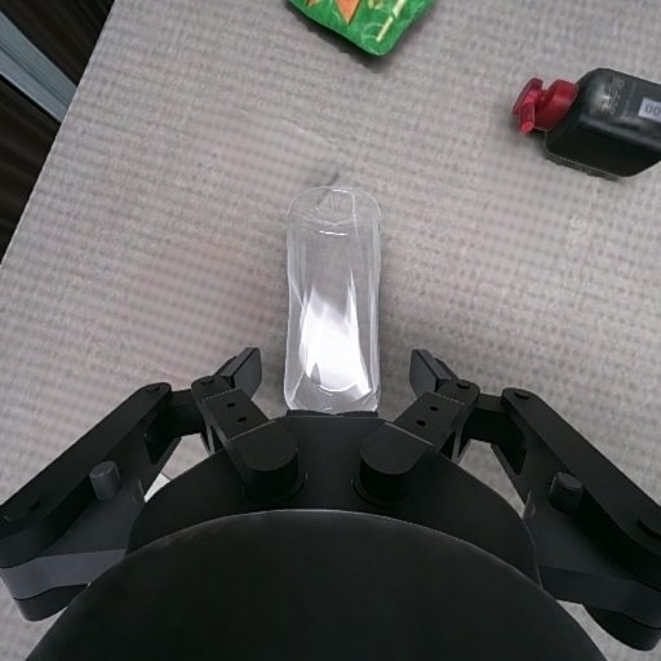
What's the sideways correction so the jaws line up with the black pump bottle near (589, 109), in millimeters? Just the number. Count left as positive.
-166
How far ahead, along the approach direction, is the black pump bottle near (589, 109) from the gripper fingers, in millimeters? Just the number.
72
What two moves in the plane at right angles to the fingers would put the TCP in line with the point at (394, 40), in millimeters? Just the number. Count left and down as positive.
(-42, -212)
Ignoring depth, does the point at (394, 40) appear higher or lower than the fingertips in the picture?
higher
